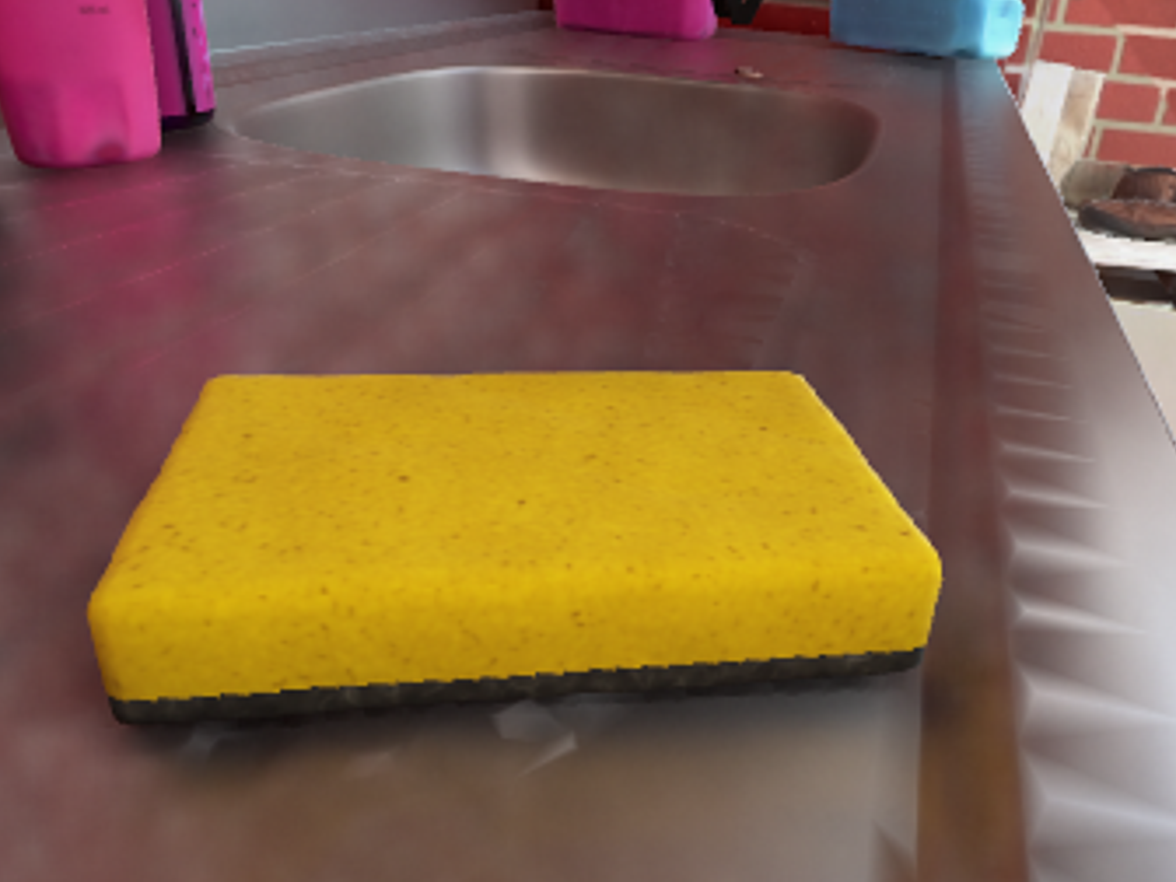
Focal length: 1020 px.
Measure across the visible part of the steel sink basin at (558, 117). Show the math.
Actual span: about 39.3 cm
Opposite edges: (263, 94), (877, 156)
Span in the image = sqrt((877 - 263)^2 + (156 - 94)^2) = 617 px
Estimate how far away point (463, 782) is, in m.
0.129
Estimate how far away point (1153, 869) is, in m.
0.113
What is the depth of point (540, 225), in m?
0.364
